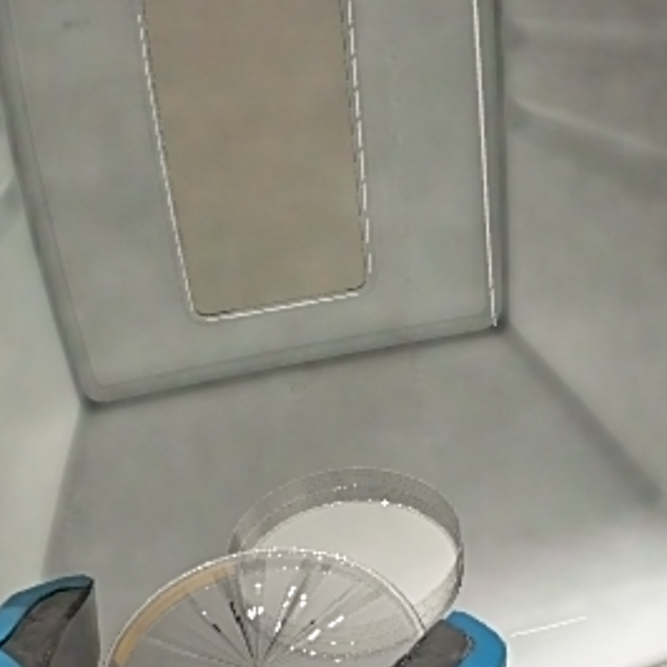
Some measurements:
[request] Is the gap between the camera and the surface at (99,492) smaller than 20 centimetres? (yes/no)
[reply] No.
[request] Is the gap between the camera and the surface at (156,364) smaller than 20 centimetres? (yes/no)
[reply] No.
[request] Is the gap between the camera and the surface at (512,555) smaller than 50 centimetres? (yes/no)
[reply] Yes.
[request] Is the gap between the camera and the surface at (382,404) smaller than 60 centimetres? (yes/no)
[reply] Yes.
[request] Is the gap between the camera and the surface at (437,304) smaller than 32 centimetres? (yes/no)
[reply] No.
[request] Is the gap between the camera and the surface at (552,1) smaller than 60 centimetres? (yes/no)
[reply] Yes.
[request] Along the viewing direction, how far away is the surface at (349,241) (cm)?
[reply] 41.3 centimetres.
[request] distance the surface at (437,304) and the surface at (156,364)
(Unit: cm)
[reply] 17.2 centimetres.
